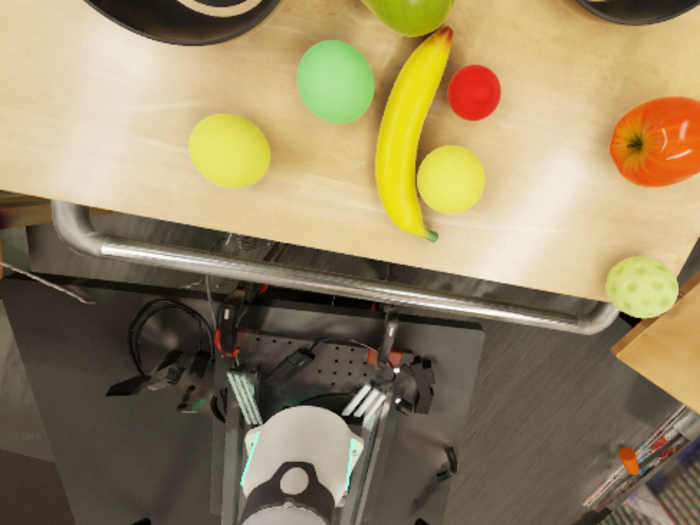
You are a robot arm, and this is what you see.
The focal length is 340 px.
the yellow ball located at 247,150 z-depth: 28.7 cm.
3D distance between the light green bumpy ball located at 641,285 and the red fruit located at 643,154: 12.9 cm.
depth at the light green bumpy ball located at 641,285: 28.5 cm.
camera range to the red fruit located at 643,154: 24.2 cm.
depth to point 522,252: 34.4 cm.
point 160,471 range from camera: 74.9 cm.
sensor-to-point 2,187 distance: 37.9 cm.
